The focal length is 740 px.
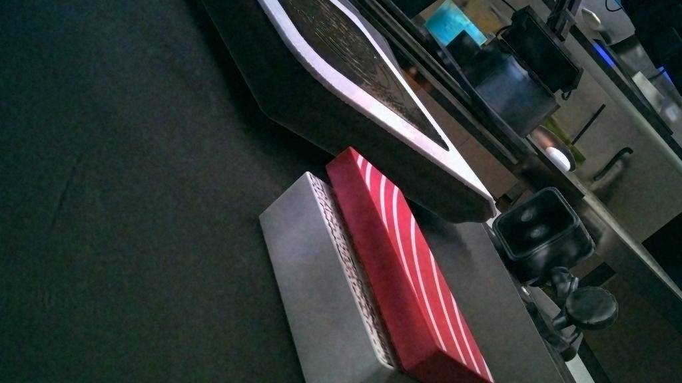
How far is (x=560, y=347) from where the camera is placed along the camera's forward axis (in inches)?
15.58

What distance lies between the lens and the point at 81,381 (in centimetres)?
12.0

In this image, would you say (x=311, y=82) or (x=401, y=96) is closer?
(x=311, y=82)

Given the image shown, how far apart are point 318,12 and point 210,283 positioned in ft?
0.644

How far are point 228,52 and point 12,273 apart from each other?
0.202m

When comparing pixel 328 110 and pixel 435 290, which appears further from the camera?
pixel 328 110

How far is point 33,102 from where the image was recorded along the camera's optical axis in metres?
0.168

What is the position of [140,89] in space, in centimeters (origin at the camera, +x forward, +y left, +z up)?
(21.8, 5.9, 3.0)

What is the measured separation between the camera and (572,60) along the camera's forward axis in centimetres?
92.0

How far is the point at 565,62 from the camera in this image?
0.907 meters

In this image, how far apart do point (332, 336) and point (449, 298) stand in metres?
0.034

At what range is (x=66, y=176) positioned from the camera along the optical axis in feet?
0.516

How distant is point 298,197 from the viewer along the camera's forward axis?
206 millimetres

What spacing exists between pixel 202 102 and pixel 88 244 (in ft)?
0.361

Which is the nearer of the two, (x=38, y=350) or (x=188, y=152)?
(x=38, y=350)

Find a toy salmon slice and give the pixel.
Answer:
(421, 334)

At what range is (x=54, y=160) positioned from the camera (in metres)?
0.158

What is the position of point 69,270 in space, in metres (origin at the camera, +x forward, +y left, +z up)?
(0.137, 0.050, -0.015)
